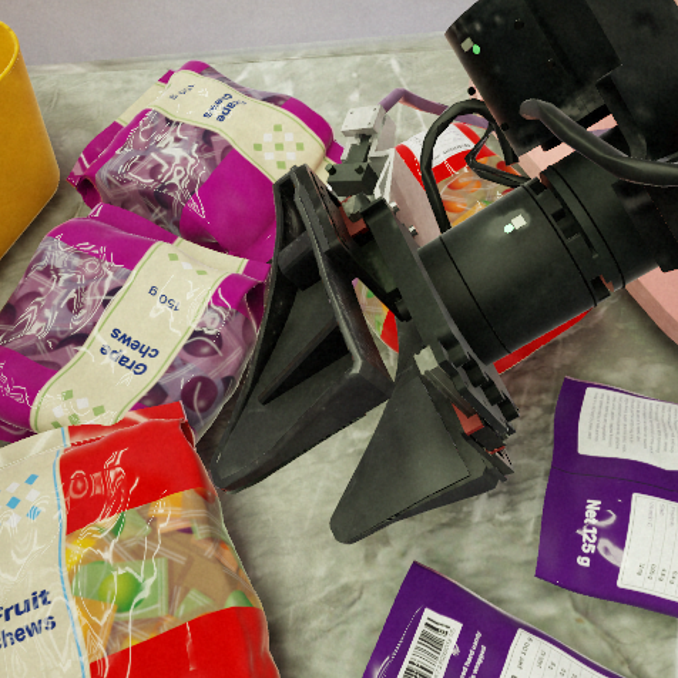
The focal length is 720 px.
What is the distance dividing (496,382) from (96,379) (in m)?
0.23

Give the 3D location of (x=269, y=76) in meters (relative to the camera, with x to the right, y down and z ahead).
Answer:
(-0.062, -0.238, 0.651)

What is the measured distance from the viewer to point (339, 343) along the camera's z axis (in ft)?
0.82

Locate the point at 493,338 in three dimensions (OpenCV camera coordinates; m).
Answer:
(0.060, 0.000, 0.278)

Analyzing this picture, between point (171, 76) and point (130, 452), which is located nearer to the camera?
point (130, 452)

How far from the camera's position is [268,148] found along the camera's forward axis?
502 mm

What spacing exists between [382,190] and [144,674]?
23.0cm

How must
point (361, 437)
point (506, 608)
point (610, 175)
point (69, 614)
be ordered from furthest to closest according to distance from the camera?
point (361, 437) > point (506, 608) > point (69, 614) > point (610, 175)

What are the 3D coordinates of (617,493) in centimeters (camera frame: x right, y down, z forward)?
(14.2, 7.9, 37.0)

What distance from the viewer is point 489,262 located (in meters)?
0.27

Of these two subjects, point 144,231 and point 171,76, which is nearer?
point 144,231

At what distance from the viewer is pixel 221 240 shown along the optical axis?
0.48m

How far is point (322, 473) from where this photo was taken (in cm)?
41.7

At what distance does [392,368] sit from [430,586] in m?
0.15

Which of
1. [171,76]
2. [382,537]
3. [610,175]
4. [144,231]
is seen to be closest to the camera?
[610,175]

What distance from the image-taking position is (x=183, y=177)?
1.580ft

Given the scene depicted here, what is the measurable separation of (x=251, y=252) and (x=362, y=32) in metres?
0.33

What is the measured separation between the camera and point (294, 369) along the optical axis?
25.4 centimetres

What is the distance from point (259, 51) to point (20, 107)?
10.45 inches

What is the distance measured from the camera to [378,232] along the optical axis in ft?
0.95

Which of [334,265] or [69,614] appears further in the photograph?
[69,614]

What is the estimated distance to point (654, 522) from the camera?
358 millimetres

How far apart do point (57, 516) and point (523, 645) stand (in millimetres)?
217
